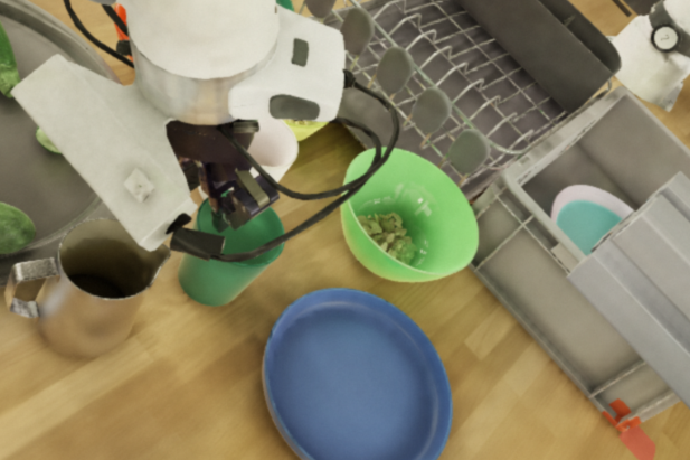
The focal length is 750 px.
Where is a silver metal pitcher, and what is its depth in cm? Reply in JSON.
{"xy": [90, 255], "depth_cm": 58.6}
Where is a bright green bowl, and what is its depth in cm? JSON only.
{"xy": [410, 182], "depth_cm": 83.1}
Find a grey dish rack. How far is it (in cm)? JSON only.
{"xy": [436, 104], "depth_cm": 79.9}
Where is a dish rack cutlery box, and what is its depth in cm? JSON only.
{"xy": [537, 9], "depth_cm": 103.0}
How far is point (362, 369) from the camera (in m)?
0.69
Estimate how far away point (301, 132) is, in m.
0.80
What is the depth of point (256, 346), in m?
0.65
